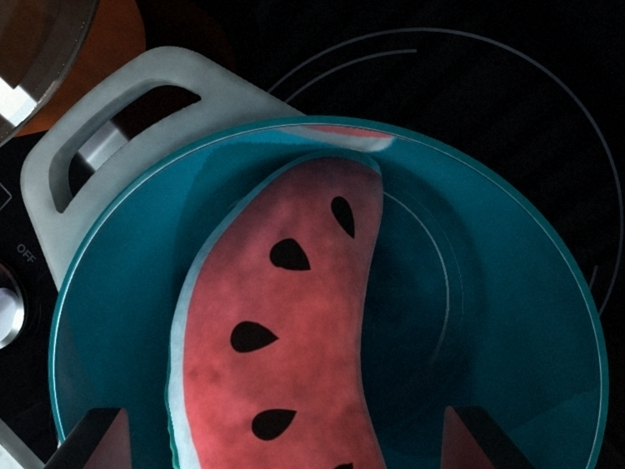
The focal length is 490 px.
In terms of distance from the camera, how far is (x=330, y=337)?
11.6 cm

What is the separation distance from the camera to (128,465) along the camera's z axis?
8.3 cm

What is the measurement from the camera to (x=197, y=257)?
12.8 centimetres

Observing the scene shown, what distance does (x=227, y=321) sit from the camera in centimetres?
11.3

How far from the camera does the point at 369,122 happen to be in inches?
3.50

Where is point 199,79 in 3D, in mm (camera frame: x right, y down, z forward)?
(-21, -28, 90)

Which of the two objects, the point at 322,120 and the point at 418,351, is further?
the point at 418,351

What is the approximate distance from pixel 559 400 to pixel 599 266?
0.078 m

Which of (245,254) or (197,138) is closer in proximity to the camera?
(197,138)

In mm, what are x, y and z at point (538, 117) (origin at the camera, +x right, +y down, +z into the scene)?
(73, -38, 164)

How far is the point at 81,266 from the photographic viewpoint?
98 mm

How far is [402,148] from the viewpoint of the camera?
0.108 meters

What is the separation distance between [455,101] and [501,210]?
7.1 centimetres

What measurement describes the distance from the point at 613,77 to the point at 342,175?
0.307ft

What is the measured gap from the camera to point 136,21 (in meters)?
0.149

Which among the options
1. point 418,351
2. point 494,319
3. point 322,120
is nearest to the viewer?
point 322,120

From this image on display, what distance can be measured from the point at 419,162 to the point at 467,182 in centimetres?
1.8
